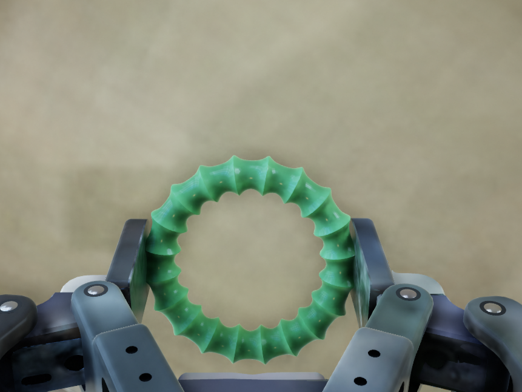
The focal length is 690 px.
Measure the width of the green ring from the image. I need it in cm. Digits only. 6.0
